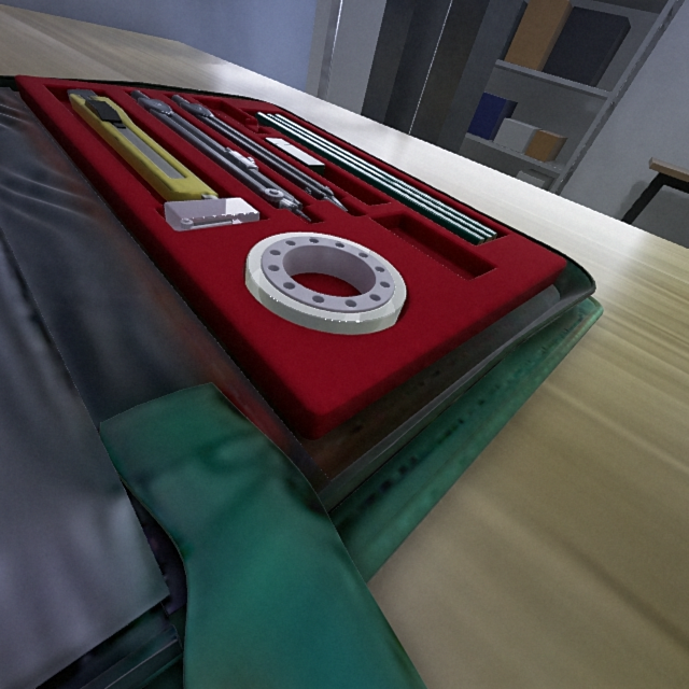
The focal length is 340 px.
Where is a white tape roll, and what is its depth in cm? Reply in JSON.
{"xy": [337, 261], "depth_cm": 10.5}
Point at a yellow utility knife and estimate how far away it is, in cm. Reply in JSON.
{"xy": [150, 154], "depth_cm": 13.3}
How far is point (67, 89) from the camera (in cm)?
17.1
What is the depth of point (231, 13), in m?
0.581
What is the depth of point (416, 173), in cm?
27.5
